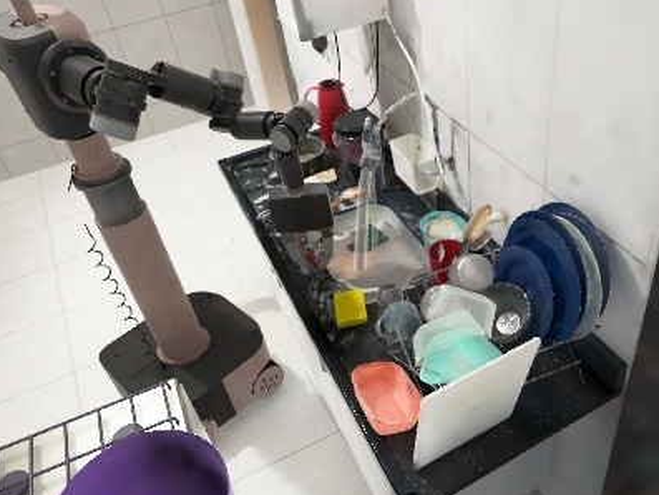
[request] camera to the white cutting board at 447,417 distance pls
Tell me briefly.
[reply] It's roughly 103 cm from the lens.
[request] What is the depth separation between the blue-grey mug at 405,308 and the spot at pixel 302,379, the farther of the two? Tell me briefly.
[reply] Looks like 108 cm.
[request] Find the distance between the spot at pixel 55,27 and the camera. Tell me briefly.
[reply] I'd say 147 cm.
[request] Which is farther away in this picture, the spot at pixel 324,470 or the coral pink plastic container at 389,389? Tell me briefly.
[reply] I think the spot at pixel 324,470.
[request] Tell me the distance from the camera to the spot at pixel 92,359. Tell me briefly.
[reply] Maybe 265 cm.
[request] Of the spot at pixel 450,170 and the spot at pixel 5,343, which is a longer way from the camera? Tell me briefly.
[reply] Farther: the spot at pixel 5,343
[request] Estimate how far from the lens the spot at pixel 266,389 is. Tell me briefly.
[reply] The spot at pixel 266,389 sits about 235 cm away.
